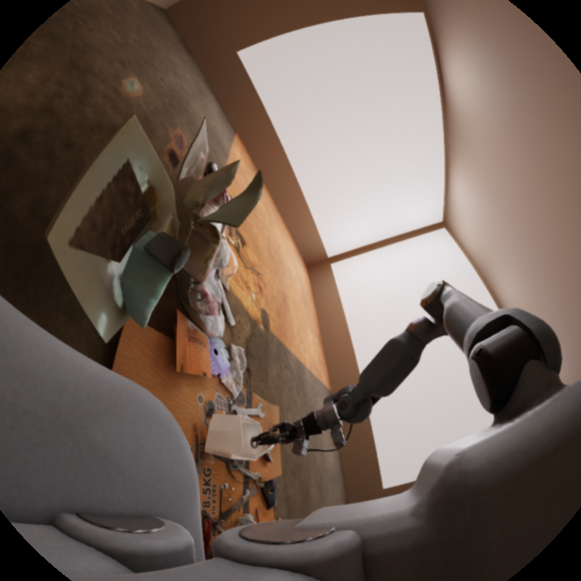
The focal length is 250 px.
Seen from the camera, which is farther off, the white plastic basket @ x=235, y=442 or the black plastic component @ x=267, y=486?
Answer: I'd go with the black plastic component.
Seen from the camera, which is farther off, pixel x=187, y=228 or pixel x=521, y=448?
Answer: I'd go with pixel x=187, y=228.
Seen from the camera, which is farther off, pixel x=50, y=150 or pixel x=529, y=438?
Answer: I'd go with pixel x=50, y=150.
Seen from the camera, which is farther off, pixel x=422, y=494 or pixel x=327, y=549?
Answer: I'd go with pixel x=422, y=494.
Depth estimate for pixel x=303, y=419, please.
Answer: The depth is 61.9 cm.
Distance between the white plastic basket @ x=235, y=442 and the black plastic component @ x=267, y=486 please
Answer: Around 46.1 cm.
